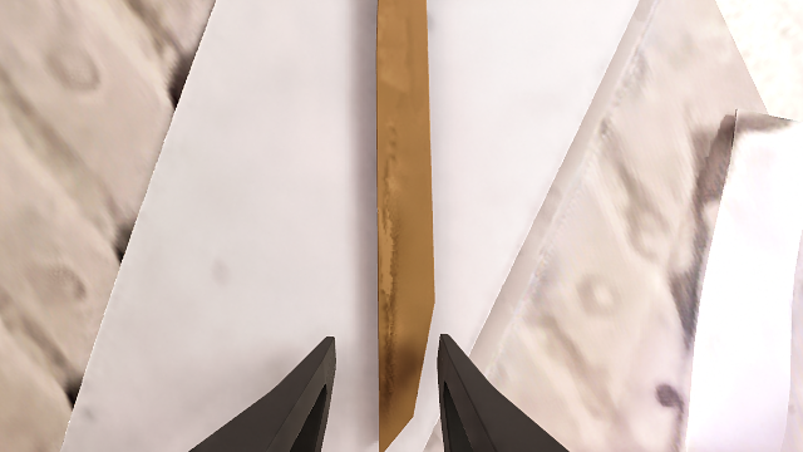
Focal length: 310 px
Would you need to slide right to line up with the point at (245, 145)? (yes/no)
Answer: No
Move the jaws to point at the point at (388, 107): how far each way (mm)? Positive means right and up.
Answer: 1, 79
Compute the lateral displacement of the point at (107, 383) from the center of the fingertips. I need it in mm. Count right as positive.
Answer: -113
